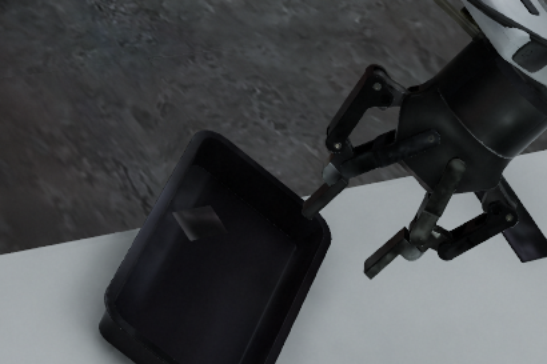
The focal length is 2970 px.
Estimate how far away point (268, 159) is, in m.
3.511
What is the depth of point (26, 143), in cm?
323.8
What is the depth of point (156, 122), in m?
3.413
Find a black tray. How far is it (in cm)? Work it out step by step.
Position in the image: (252, 282)
Edges: (138, 233), (294, 321)
Apparent size = sqrt((294 - 138)^2 + (321 - 233)^2) = 179 px
True size: about 12.3 cm
Depth = focal length * true size / apparent size = 2970 * 12.3 / 179 = 204.1 cm
